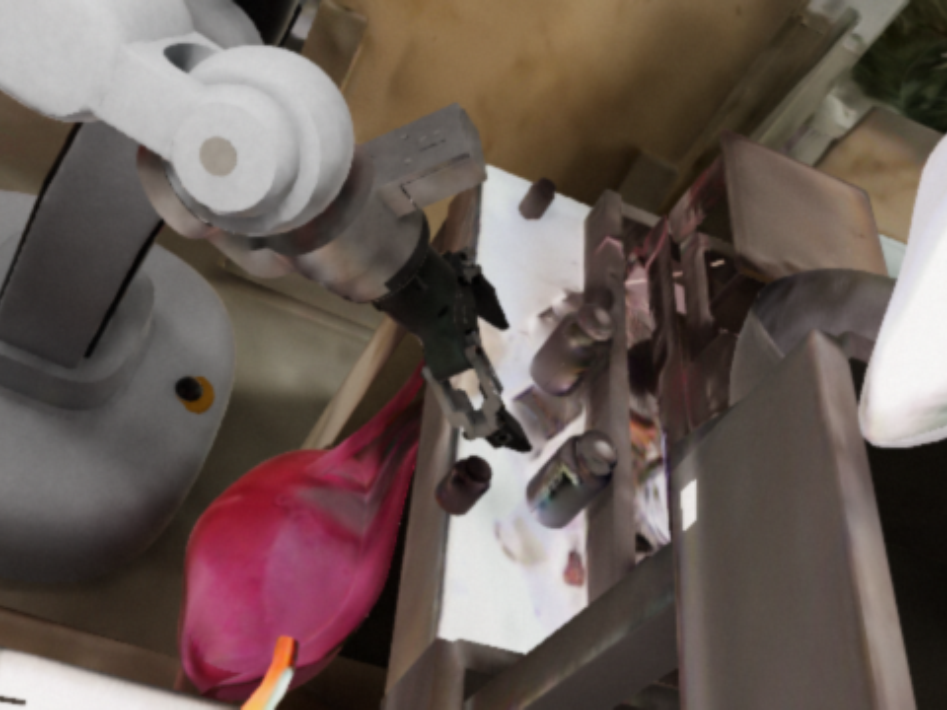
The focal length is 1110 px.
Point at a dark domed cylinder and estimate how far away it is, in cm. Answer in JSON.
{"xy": [559, 499], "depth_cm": 86.4}
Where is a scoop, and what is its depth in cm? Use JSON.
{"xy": [283, 655], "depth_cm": 72.2}
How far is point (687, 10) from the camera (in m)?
1.711
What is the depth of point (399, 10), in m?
1.753
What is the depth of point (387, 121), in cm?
188.3
